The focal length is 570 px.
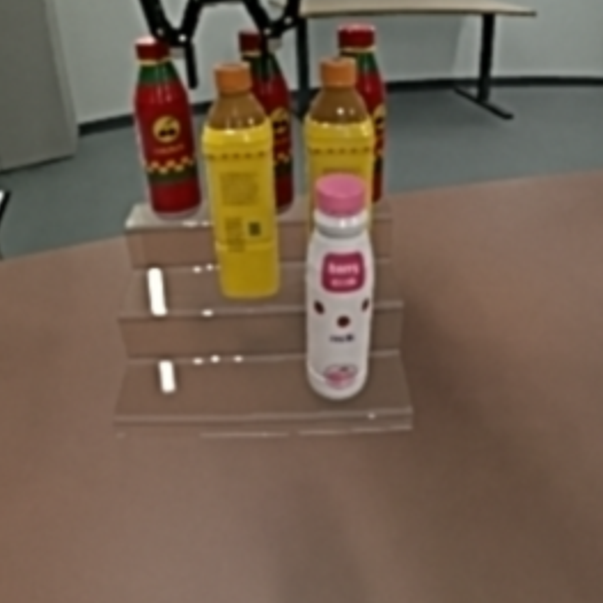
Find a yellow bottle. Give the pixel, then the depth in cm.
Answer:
[255,246], 52.4 cm

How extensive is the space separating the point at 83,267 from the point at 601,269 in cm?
74.7

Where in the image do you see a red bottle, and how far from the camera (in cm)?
[161,106], 50.8 cm

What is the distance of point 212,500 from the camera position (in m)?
0.47

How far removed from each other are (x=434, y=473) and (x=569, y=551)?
142mm

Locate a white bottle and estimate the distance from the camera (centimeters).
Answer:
(340,345), 48.7 centimeters

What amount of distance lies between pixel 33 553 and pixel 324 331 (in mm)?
319

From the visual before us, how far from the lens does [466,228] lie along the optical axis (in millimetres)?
831

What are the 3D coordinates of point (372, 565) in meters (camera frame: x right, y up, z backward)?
(0.059, -0.208, -0.414)

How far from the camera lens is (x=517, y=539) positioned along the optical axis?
1.389 feet

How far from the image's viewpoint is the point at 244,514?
45.4 centimetres

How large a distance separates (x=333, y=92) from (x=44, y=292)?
0.49m

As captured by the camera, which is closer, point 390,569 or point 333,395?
point 390,569

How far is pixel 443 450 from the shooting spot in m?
0.51

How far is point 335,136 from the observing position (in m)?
0.46

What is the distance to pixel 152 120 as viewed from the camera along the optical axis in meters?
0.51

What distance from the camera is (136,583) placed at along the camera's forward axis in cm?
39.8

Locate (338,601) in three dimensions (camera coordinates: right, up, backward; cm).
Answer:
(3.1, -22.8, -38.9)
